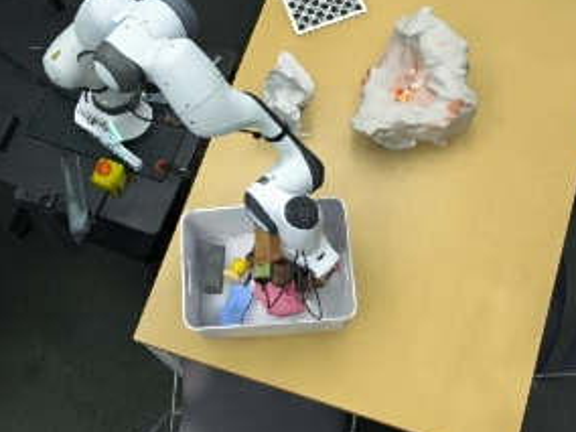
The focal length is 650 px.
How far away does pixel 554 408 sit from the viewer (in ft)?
8.071

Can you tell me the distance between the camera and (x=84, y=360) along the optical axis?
2.546 m

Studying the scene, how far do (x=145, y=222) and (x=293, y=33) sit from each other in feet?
2.237

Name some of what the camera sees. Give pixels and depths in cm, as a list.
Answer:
- white basket (205, 232): 164.7 cm
- white plastic bag (422, 49): 169.5 cm

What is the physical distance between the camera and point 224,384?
1.742 meters

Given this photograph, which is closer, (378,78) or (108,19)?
(108,19)

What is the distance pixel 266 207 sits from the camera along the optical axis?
1.308 metres

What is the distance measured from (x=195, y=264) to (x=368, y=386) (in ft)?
1.678

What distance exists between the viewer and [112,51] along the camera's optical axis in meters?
1.190

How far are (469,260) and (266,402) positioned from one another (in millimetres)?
633

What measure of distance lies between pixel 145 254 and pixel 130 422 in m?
0.667

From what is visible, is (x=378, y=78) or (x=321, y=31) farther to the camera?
(x=321, y=31)

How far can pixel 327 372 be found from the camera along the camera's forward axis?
1540 millimetres

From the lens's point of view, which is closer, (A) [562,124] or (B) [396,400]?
(B) [396,400]

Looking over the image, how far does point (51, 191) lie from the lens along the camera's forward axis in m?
1.798

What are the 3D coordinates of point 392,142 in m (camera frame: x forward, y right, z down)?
(1.751, 0.260, -0.183)

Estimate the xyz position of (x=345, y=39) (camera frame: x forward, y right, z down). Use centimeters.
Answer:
(190.4, 15.1, -48.5)

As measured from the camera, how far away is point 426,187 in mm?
1720
